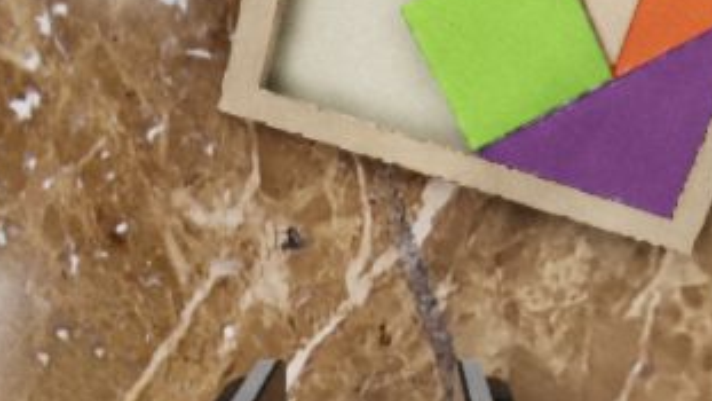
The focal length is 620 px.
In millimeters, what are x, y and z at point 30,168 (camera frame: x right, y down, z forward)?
(-108, -10, 222)

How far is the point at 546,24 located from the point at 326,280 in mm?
110

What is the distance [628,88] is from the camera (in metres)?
0.189

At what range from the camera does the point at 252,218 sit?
218 millimetres

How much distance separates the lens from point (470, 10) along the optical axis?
190 millimetres

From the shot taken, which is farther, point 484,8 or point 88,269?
point 88,269

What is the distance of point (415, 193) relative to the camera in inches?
8.33

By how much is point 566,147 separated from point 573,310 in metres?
0.060

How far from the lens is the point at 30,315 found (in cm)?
22.9

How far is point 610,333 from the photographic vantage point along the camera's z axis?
212 millimetres

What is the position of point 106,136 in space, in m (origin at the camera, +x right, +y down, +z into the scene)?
(-0.082, -0.020, 0.218)

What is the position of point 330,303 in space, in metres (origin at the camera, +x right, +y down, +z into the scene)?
(-0.008, 0.037, 0.219)

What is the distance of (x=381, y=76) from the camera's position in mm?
205

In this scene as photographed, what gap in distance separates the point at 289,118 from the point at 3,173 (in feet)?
0.335

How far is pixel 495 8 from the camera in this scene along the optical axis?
189 millimetres

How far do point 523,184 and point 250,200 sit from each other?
0.301 ft

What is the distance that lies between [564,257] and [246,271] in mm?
112

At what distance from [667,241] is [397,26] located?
11.1 centimetres

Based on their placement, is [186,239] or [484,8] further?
[186,239]

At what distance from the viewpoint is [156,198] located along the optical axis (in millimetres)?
220
